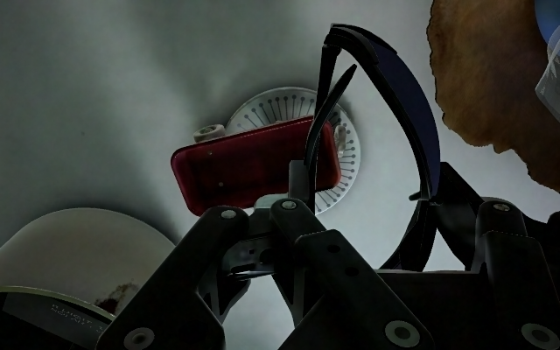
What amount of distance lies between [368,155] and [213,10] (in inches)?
5.83

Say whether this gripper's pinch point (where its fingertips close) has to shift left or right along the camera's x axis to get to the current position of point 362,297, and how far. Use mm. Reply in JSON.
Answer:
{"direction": "left", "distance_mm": 20}

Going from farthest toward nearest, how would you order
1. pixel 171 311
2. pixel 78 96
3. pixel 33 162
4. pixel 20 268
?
1. pixel 33 162
2. pixel 78 96
3. pixel 20 268
4. pixel 171 311

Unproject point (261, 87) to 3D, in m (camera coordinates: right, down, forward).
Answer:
(-0.013, -0.061, 0.273)

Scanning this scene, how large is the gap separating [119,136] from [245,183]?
102 millimetres

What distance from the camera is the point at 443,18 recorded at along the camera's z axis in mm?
210

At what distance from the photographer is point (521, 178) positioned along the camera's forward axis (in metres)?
0.303

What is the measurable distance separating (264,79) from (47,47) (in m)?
0.145

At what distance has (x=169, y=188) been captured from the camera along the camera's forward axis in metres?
0.305

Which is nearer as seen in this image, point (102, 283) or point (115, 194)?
point (102, 283)

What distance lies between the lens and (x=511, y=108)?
0.239 metres

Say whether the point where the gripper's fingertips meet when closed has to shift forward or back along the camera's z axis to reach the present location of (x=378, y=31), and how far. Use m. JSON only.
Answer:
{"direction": "forward", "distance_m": 0.087}

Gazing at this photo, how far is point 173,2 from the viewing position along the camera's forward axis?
24.9 cm

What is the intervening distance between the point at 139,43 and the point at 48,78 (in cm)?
7.0

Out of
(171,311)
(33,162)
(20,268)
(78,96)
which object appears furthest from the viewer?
(33,162)

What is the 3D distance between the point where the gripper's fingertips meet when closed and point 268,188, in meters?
0.104

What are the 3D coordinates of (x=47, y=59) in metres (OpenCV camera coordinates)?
(-0.157, -0.078, 0.264)

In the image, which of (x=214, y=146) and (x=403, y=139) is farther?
(x=403, y=139)

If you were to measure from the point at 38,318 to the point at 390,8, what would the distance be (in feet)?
1.012

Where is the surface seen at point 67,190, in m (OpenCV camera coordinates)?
(-0.165, 0.012, 0.306)

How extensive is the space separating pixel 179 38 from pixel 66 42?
0.246ft

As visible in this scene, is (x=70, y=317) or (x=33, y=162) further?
(x=33, y=162)

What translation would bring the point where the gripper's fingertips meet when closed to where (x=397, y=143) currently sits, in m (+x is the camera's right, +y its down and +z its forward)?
(0.050, -0.025, 0.120)

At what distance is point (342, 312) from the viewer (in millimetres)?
80

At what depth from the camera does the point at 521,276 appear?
0.085 metres

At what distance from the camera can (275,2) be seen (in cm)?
25.0

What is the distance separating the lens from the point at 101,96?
0.901ft
